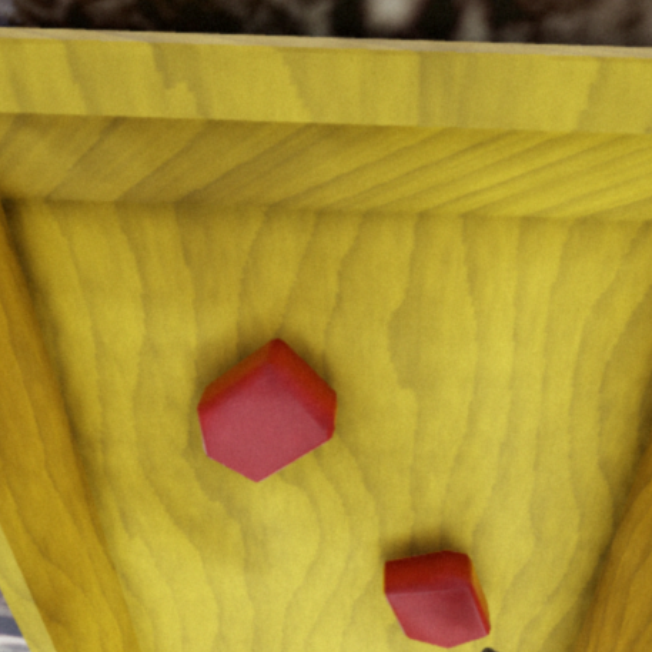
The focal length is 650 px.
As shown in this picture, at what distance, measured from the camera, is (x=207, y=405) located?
0.266 ft

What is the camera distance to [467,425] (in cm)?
8.7

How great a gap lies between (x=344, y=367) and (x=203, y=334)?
1.8cm

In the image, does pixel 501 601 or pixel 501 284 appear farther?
pixel 501 601

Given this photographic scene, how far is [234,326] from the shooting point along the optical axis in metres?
0.082

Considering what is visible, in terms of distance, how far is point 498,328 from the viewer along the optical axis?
0.257 ft

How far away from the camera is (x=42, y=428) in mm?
86

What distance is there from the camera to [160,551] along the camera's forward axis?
0.106 metres

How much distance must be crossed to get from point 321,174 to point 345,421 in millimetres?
36

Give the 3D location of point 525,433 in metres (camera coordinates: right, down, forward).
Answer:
(0.027, 0.015, 0.086)

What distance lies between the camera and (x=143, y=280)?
8.0 centimetres

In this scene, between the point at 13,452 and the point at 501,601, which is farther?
the point at 501,601

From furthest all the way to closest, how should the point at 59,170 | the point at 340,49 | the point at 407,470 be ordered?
1. the point at 407,470
2. the point at 59,170
3. the point at 340,49

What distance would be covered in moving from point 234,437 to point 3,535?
0.094 feet

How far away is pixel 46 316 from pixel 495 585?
0.079m

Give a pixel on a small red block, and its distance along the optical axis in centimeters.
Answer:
[437,602], 9.6 centimeters

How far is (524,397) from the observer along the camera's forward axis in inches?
3.28

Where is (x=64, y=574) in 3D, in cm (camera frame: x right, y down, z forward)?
(-3.7, 3.5, 9.2)
